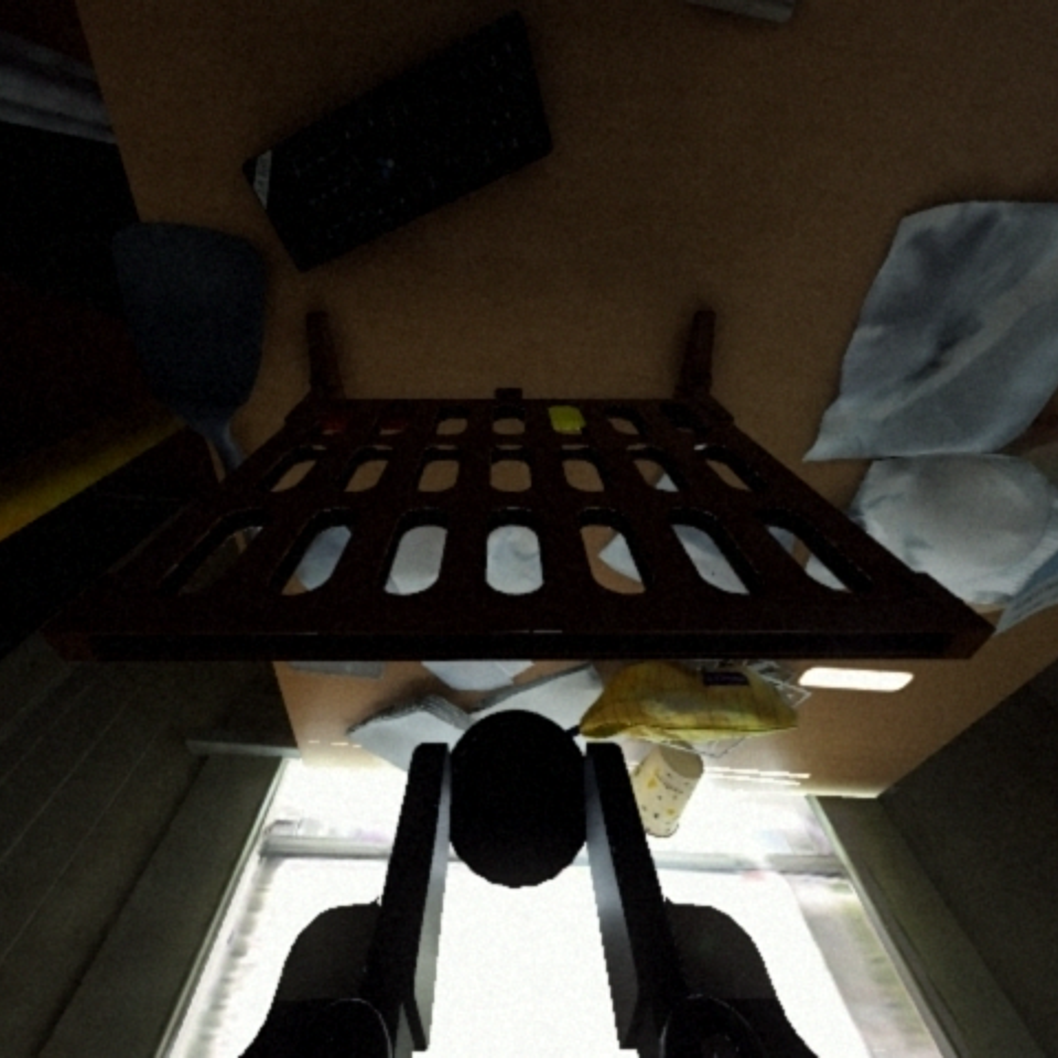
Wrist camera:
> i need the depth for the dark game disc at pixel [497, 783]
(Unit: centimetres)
Close to 9.4cm.
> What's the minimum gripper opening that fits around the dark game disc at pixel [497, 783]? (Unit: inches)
1.2in, roughly.
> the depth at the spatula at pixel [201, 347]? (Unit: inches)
I'd estimate 11.2in.
